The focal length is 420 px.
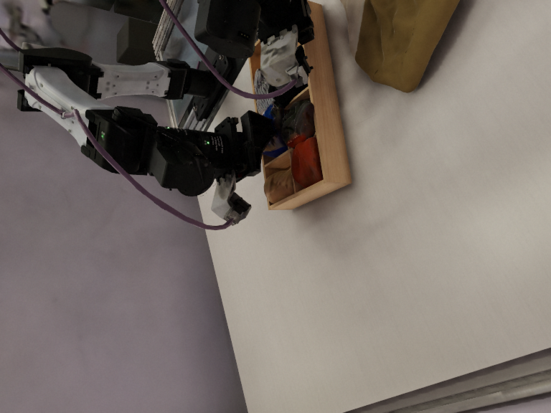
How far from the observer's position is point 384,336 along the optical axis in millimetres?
578

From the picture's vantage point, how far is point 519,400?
0.48 metres

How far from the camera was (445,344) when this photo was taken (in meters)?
0.50

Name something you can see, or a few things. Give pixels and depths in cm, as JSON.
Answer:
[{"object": "rust-red folded underwear", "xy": [305, 171], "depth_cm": 64.7}, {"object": "wooden compartment box", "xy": [323, 121], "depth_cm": 63.4}, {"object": "dark grey rolled underwear", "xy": [300, 122], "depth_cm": 63.3}]

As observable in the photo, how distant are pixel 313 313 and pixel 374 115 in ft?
1.11

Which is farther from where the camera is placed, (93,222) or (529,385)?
(93,222)

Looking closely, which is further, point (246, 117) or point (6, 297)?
point (6, 297)

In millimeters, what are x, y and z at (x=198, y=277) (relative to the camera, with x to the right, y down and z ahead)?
(-201, 184, 1091)

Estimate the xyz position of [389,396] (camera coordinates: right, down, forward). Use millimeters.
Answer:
(155, 257, 568)

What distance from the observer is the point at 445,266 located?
0.50 metres

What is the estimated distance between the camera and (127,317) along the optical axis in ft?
3.11

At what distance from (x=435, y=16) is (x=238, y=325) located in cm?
70.2

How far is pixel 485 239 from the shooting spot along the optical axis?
462mm

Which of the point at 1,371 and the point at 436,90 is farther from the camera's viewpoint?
the point at 1,371

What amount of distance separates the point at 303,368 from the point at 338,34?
0.56 metres

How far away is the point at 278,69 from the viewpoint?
569 mm

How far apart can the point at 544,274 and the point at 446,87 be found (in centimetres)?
23.6

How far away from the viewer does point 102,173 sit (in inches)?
43.80
